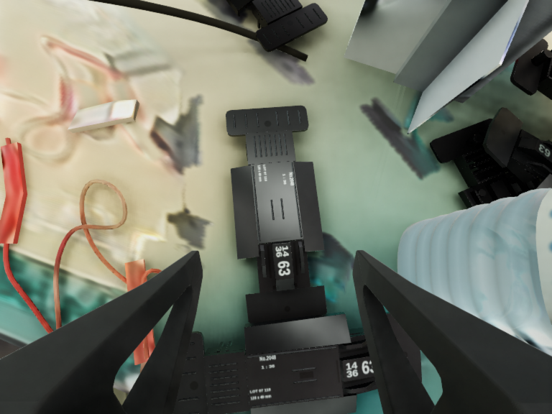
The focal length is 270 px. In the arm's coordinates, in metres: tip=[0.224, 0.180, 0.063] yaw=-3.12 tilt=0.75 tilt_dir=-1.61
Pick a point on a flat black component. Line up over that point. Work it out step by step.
Flat black component: pixel (283, 213)
Going straight down, the gripper lands at: (274, 261)
Error right in the picture ≈ 0.005 m
Error up in the picture ≈ 0.026 m
Picture right, in the arm's axes = (cos(yaw), sin(yaw)) = (cos(-3.12), sin(-3.12)) = (-1.000, -0.022)
Picture up, in the arm's axes = (-sin(yaw), cos(yaw)) = (0.022, -1.000)
Move = error right * picture right + error up * picture up = 0.005 * (-1.000, -0.022) + 0.026 * (0.022, -1.000) = (-0.004, -0.026) m
Target = tip + move = (0.224, 0.180) + (-0.004, -0.026) = (0.220, 0.154) m
Length of the move = sqrt((-0.004)^2 + (-0.026)^2) = 0.026 m
Lined up already (within 0.02 m)? 0.026 >= 0.02, so no
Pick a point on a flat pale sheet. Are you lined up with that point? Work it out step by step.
Flat pale sheet: pixel (491, 42)
Going straight down, the gripper lands at: (274, 261)
Error right in the picture ≈ 0.095 m
Error up in the picture ≈ 0.095 m
Picture right, in the arm's axes = (cos(yaw), sin(yaw)) = (cos(-3.12), sin(-3.12)) = (-1.000, -0.022)
Picture up, in the arm's axes = (-sin(yaw), cos(yaw)) = (0.022, -1.000)
Move = error right * picture right + error up * picture up = 0.095 * (-1.000, -0.022) + 0.095 * (0.022, -1.000) = (-0.093, -0.097) m
Target = tip + move = (0.224, 0.180) + (-0.093, -0.097) = (0.131, 0.083) m
Length of the move = sqrt((-0.093)^2 + (-0.097)^2) = 0.134 m
Lined up (within 0.02 m)? 0.134 >= 0.02, so no
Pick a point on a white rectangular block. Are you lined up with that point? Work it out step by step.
White rectangular block: pixel (120, 112)
Going straight down, the gripper lands at: (274, 261)
Error right in the picture ≈ -0.096 m
Error up in the picture ≈ 0.092 m
Picture right, in the arm's axes = (cos(yaw), sin(yaw)) = (cos(-3.12), sin(-3.12)) = (-1.000, -0.022)
Picture up, in the arm's axes = (-sin(yaw), cos(yaw)) = (0.022, -1.000)
Move = error right * picture right + error up * picture up = -0.096 * (-1.000, -0.022) + 0.092 * (0.022, -1.000) = (0.098, -0.090) m
Target = tip + move = (0.224, 0.180) + (0.098, -0.090) = (0.322, 0.090) m
Length of the move = sqrt(0.098^2 + (-0.090)^2) = 0.133 m
Lined up (within 0.02 m)? 0.133 >= 0.02, so no
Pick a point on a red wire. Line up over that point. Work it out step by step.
Red wire: pixel (14, 184)
Going straight down, the gripper lands at: (274, 261)
Error right in the picture ≈ -0.153 m
Error up in the picture ≈ 0.045 m
Picture right, in the arm's axes = (cos(yaw), sin(yaw)) = (cos(-3.12), sin(-3.12)) = (-1.000, -0.022)
Picture up, in the arm's axes = (-sin(yaw), cos(yaw)) = (0.022, -1.000)
Move = error right * picture right + error up * picture up = -0.153 * (-1.000, -0.022) + 0.045 * (0.022, -1.000) = (0.154, -0.042) m
Target = tip + move = (0.224, 0.180) + (0.154, -0.042) = (0.378, 0.138) m
Length of the move = sqrt(0.154^2 + (-0.042)^2) = 0.160 m
Lined up already (within 0.02 m)? 0.160 >= 0.02, so no
